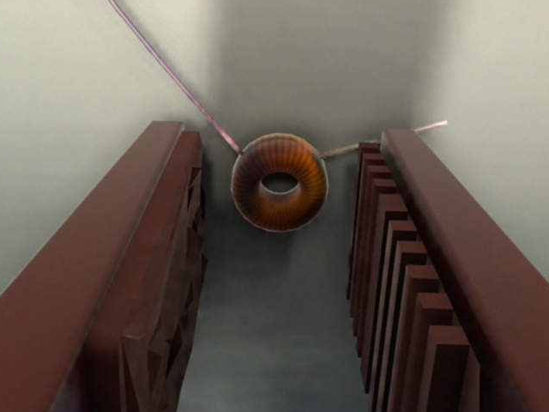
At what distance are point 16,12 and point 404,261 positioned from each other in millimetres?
57

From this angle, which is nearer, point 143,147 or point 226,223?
point 143,147

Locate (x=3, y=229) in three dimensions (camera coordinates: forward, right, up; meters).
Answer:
(0.093, -0.039, -0.003)

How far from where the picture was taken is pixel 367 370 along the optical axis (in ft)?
0.209

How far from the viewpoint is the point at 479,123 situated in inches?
3.32

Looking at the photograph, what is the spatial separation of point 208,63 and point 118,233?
38 mm

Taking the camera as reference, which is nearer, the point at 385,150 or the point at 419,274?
the point at 419,274

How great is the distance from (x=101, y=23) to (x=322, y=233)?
0.132 feet

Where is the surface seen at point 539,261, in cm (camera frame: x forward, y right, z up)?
(9.5, 3.9, -0.8)

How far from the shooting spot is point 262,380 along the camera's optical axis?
0.107 meters

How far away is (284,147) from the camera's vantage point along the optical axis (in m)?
0.080

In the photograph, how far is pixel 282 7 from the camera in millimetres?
78

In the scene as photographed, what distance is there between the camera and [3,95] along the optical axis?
83mm

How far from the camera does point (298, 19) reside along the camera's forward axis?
0.256 feet

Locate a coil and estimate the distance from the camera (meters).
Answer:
(263,148), 0.080 meters

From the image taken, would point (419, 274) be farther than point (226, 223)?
No

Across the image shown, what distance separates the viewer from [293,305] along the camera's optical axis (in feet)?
0.325
